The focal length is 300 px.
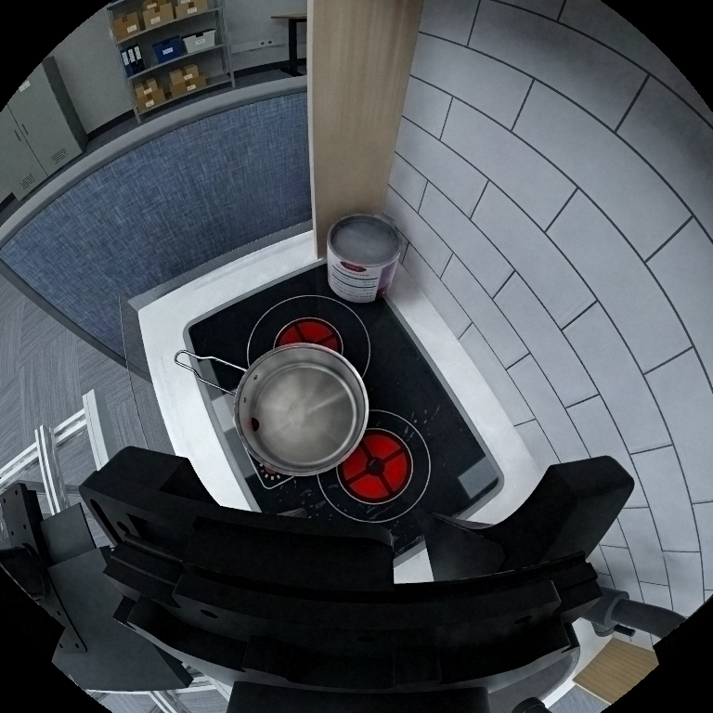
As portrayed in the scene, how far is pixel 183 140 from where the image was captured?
200mm

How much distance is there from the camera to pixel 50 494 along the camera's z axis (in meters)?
0.174

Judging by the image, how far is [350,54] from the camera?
0.382 feet

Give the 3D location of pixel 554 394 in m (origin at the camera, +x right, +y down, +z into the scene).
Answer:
(0.145, 0.028, 0.183)

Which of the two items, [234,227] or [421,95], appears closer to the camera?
[421,95]

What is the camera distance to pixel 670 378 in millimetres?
92

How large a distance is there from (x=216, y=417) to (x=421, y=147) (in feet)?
0.888

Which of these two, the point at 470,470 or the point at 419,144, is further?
the point at 470,470

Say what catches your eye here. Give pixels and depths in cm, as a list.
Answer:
- silver cooking pot (297, 402): 23.5 cm

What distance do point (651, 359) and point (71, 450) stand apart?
143.0 centimetres

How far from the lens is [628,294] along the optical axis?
10.4 cm

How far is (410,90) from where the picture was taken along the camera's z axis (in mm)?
154

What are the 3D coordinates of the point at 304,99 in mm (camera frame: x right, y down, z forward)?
(-55, -269, 227)

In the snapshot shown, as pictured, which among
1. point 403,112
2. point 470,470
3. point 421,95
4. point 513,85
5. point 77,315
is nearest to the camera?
point 513,85

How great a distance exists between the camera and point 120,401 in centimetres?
81.9

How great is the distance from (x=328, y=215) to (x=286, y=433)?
192mm

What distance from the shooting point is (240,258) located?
29.2 centimetres

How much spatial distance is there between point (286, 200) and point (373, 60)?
0.243 m
